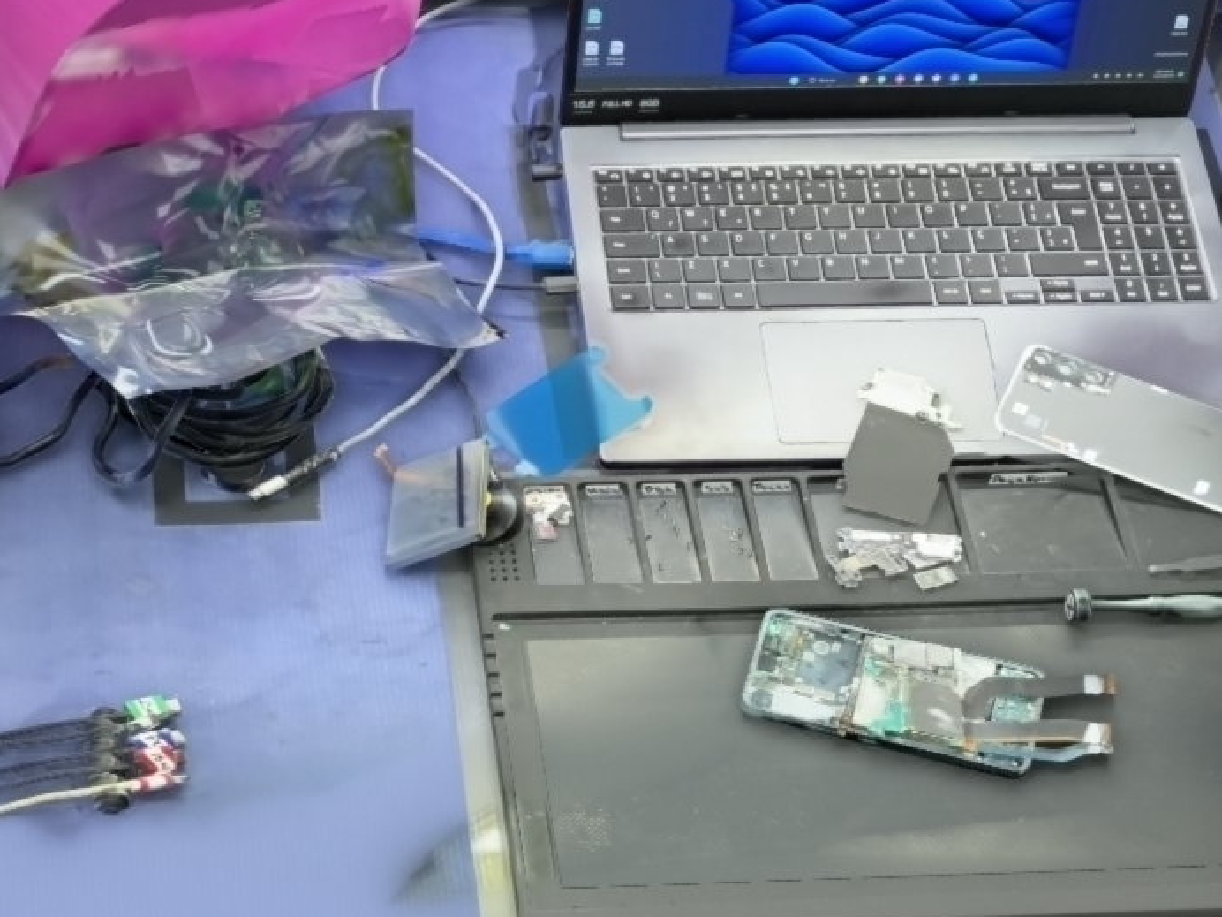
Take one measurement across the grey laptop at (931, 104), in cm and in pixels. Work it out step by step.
Real span ≈ 36.0 cm
Edge pixels: (560, 108), (1193, 102)
Apparent span = √((1193 − 560)² + (108 − 102)²) = 633 px
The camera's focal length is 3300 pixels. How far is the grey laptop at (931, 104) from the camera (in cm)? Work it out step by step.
Depth = focal length × real span ÷ apparent span = 3300 × 36.0 ÷ 633 = 187.7 cm
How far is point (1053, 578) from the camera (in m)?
1.673
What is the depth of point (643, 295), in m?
1.780
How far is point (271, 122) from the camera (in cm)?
175.4
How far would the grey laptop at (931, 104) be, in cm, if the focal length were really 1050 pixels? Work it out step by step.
Depth = focal length × real span ÷ apparent span = 1050 × 36.0 ÷ 633 = 59.7 cm
